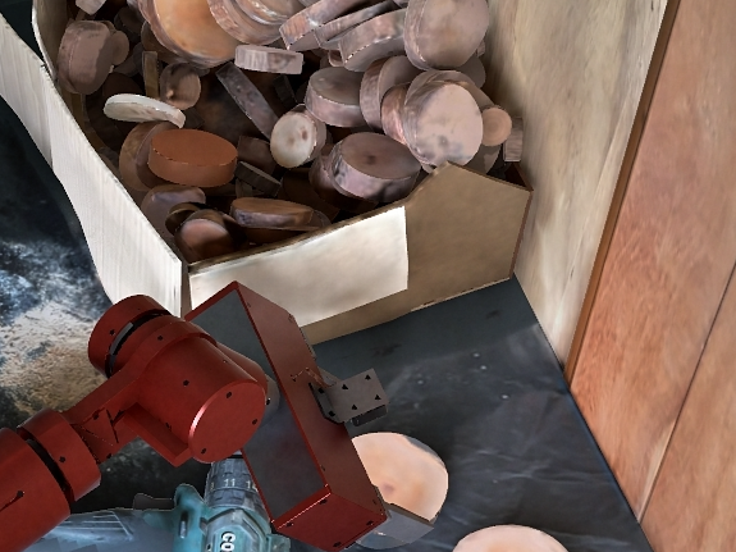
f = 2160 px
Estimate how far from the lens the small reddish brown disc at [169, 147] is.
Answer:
1.52 metres.
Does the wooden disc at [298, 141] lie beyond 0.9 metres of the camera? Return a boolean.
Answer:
True
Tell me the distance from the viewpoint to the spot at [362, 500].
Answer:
1.32 metres.
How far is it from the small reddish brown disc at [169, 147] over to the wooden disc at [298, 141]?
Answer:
0.10 metres.
